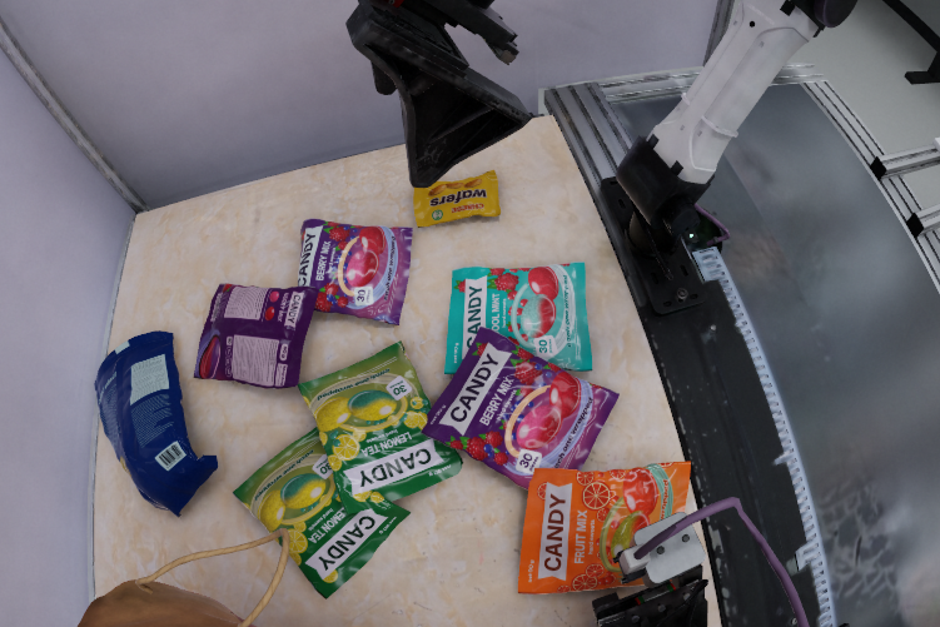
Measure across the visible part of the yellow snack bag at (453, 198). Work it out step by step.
True span ≈ 11.1 cm
Edge pixels: (413, 205), (497, 192)
Span in pixels = √((497 - 413)² + (205 - 192)²) = 85 px
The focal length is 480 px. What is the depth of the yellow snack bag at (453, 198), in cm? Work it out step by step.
Distance = focal length × true span / span in pixels = 480 × 11.1 / 85 = 62.7 cm
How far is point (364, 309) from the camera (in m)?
0.549
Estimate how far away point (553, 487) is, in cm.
39.8
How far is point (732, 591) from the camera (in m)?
0.320
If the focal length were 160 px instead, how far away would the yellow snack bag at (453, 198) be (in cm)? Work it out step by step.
Distance = focal length × true span / span in pixels = 160 × 11.1 / 85 = 20.9 cm
